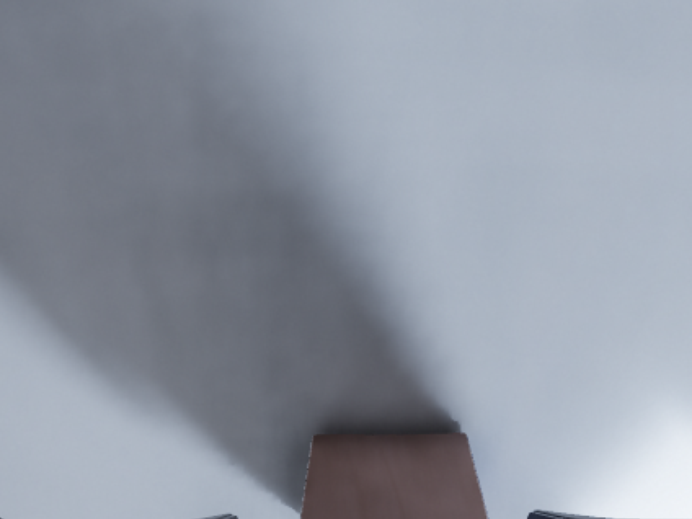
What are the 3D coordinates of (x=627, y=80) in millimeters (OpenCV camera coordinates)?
(61, -39, 89)

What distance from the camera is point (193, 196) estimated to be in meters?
0.102

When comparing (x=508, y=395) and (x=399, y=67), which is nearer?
(x=399, y=67)

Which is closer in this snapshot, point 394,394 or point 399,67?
point 399,67

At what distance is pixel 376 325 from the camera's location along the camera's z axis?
0.361 feet

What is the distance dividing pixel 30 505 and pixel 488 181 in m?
0.192

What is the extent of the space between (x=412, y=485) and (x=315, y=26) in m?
0.100

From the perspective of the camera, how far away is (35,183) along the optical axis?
102mm

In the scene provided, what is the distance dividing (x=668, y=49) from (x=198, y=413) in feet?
0.480

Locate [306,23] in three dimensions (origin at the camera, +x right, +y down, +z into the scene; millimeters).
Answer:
(-8, -47, 89)

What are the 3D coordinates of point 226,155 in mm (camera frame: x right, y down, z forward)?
(-25, -22, 99)

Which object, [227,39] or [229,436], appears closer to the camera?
[227,39]

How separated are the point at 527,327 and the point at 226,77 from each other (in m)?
0.087

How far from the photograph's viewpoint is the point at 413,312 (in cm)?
10.9

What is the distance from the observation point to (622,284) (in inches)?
4.10

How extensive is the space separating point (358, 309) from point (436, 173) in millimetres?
35

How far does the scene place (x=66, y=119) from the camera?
9.7 centimetres

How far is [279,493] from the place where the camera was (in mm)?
129

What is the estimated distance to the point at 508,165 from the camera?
9.7 cm

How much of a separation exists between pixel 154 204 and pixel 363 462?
77 mm

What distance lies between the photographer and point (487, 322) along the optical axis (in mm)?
109
